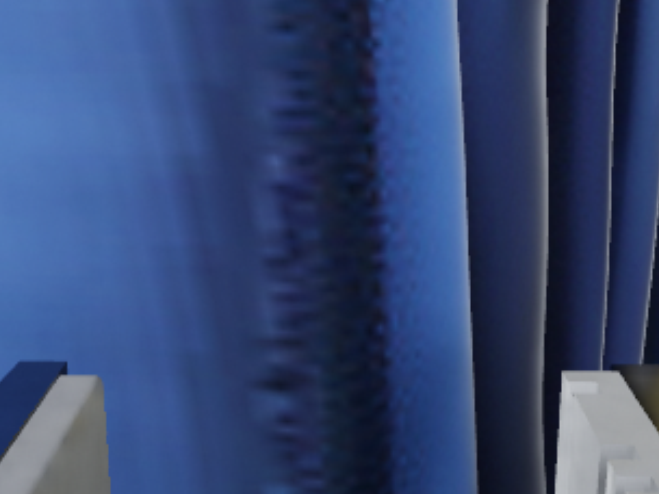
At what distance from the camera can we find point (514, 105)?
0.140 m

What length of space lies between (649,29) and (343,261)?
4.02 inches

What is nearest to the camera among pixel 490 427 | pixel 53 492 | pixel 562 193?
pixel 53 492

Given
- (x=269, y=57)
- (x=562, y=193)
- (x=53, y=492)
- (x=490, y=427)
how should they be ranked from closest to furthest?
1. (x=53, y=492)
2. (x=269, y=57)
3. (x=490, y=427)
4. (x=562, y=193)

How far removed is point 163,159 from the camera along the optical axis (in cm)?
10.5

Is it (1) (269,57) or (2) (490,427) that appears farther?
(2) (490,427)

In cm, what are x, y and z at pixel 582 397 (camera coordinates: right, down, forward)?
(1.7, 1.0, 7.2)

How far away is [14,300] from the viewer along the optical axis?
4.34 inches

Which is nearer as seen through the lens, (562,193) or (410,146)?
(410,146)

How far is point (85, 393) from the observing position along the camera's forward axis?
74mm

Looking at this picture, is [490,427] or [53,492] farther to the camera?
[490,427]

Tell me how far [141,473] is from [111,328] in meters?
0.016

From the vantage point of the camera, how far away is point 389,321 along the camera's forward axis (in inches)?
4.19

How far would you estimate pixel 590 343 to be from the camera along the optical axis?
17.6cm

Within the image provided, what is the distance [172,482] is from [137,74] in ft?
0.138

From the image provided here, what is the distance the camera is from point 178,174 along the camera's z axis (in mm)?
105

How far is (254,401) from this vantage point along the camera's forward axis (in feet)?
0.350

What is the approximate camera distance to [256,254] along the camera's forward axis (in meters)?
0.105

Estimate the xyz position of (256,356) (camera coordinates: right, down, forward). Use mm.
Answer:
(-7, 11, 106)

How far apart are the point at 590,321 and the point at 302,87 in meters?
0.090

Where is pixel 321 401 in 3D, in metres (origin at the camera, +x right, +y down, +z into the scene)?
(-0.001, 0.015, 0.105)

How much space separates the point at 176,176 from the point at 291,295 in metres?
0.017

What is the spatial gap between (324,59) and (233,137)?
0.012 metres
